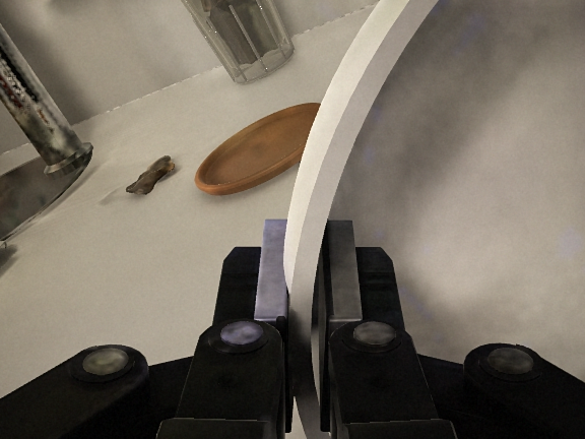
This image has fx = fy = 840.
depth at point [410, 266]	7.5 inches
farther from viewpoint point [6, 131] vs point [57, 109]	point [6, 131]
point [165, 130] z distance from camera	28.9 inches
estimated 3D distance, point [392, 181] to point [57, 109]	26.0 inches
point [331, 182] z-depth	5.0 inches
